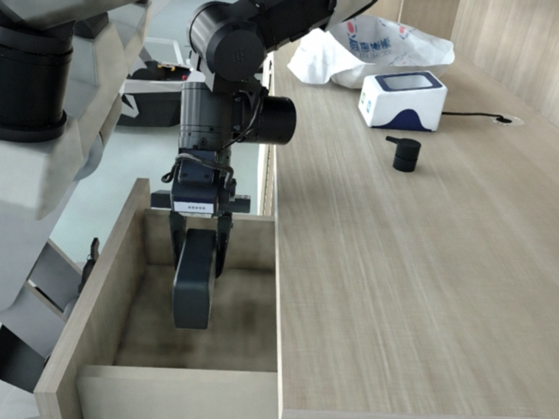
Operator: Of the two, the white barcode scanner near (422, 90) and point (327, 383), which one is farther back? Answer in a sentence.
Robot: The white barcode scanner near (422, 90) is further away.
Operator: depth from camera for point (428, 36)
Tell me briefly.
Robot: 101.4 centimetres, roughly.
Operator: What is the depth value of point (356, 138)? Answer in a sentence.
Robot: The depth is 73.0 centimetres.
Operator: Point (428, 36) from the white barcode scanner near (422, 90), distance? Tell me briefly.
Robot: About 33.8 centimetres apart.
Operator: Depth of point (233, 146) from the viewer? Tell me briefly.
Robot: Looks like 245.5 centimetres.
Operator: Point (364, 347) is it farther from camera than point (67, 234)?
Robot: Nope
Operator: Range to point (510, 84)? Tell me briefly.
Robot: 101.5 centimetres from the camera.
